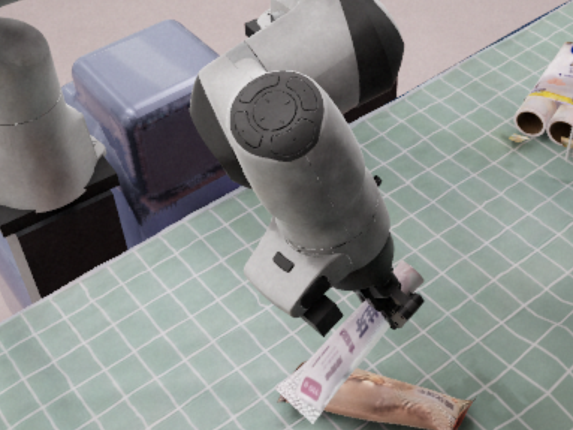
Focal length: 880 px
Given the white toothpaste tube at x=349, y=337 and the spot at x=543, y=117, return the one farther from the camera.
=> the spot at x=543, y=117
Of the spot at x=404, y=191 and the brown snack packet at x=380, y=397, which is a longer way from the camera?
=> the spot at x=404, y=191
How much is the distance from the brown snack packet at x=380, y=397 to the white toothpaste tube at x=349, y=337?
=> 0.096 m
